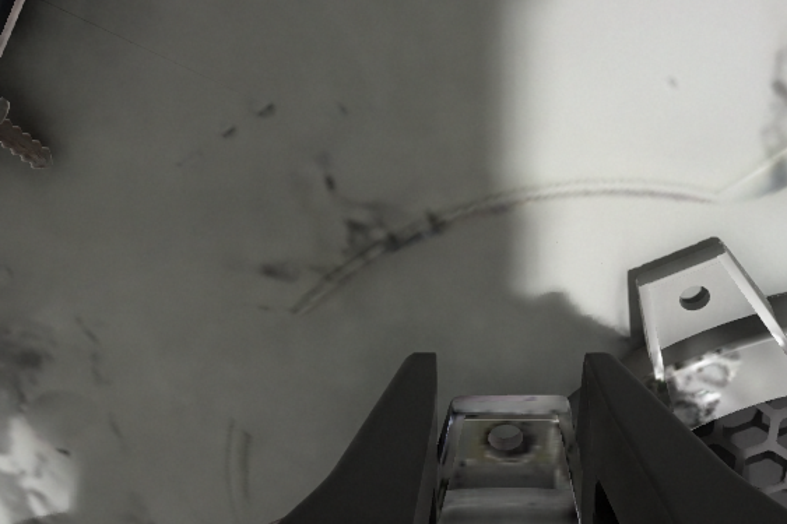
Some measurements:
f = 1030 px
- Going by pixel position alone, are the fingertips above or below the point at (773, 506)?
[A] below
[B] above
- [B]
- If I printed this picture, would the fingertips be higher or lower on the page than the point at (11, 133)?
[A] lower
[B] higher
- [A]
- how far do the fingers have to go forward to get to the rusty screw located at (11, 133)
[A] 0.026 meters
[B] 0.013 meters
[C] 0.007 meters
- [A]
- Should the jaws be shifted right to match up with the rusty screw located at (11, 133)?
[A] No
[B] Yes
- [A]
